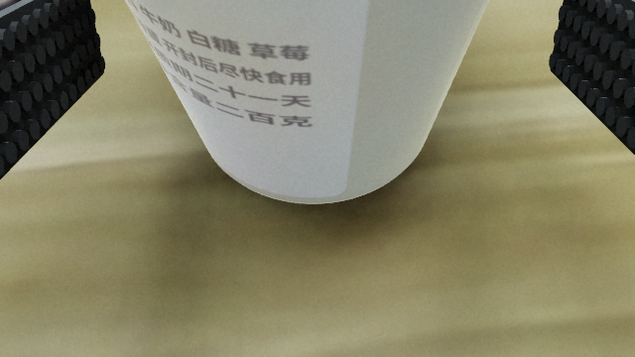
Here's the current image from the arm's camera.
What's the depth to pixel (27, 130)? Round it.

Close to 9 centimetres.

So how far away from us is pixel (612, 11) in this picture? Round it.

Approximately 9 centimetres.

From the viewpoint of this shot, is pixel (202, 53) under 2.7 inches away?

No.

